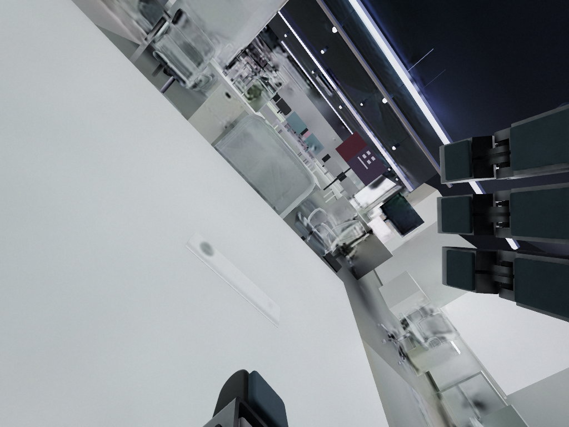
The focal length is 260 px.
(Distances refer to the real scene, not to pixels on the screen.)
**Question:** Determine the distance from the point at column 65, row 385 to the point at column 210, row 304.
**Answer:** Best guess: 9.8 in.

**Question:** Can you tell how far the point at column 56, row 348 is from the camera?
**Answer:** Somewhere near 11.1 in.

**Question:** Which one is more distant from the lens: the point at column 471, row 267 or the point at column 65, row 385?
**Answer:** I think the point at column 65, row 385.

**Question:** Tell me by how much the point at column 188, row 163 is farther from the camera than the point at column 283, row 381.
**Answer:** I'd say 12.1 in.

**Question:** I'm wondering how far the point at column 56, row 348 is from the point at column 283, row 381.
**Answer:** They're about 15.6 in apart.

